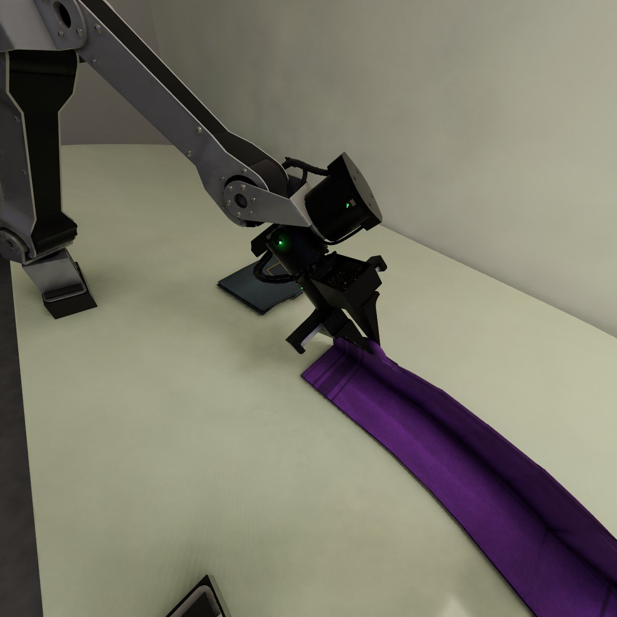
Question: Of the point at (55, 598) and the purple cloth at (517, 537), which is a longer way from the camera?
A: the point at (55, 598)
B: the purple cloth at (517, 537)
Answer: B

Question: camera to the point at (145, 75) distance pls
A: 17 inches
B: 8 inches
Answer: B

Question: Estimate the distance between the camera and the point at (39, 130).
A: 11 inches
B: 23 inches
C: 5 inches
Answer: A

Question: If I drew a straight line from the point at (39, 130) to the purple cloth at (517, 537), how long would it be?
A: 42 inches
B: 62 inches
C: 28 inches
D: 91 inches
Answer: C

